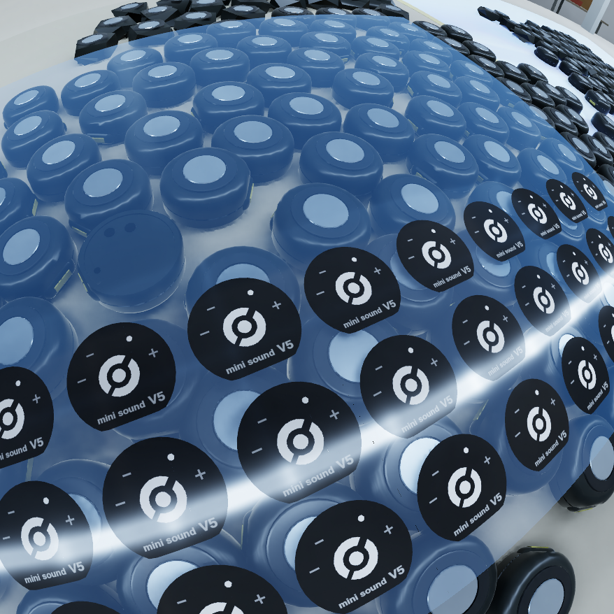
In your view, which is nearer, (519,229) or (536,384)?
(536,384)

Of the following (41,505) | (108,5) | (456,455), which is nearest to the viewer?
(41,505)

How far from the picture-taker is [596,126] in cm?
22.6

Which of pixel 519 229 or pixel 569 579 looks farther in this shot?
pixel 519 229

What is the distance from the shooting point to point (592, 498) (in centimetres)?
7.7

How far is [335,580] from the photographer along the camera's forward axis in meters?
0.060

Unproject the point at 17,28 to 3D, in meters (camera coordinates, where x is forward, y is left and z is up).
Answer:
(0.207, 0.262, 0.272)

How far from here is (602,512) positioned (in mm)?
86

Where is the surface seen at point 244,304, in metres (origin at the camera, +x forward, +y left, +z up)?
(0.082, 0.014, 0.001)

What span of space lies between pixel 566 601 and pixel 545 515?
2.8 centimetres

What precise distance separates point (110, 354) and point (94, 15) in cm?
32.2

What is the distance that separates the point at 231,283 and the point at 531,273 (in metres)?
0.092

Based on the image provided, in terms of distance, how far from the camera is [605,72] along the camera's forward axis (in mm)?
355

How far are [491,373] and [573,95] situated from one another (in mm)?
295

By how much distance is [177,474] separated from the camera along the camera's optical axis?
6.3 centimetres

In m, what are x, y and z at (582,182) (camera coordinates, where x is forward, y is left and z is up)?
(0.142, -0.135, 0.060)

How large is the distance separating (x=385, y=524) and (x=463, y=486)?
20 mm

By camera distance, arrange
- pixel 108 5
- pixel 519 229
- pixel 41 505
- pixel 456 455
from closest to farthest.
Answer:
pixel 41 505 → pixel 456 455 → pixel 519 229 → pixel 108 5

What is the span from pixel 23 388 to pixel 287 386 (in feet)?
0.192

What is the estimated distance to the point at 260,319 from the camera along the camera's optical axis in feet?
0.266

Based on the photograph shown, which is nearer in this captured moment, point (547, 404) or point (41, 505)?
point (41, 505)

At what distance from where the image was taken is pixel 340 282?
0.092 m

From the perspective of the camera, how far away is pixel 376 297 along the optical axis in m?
0.091
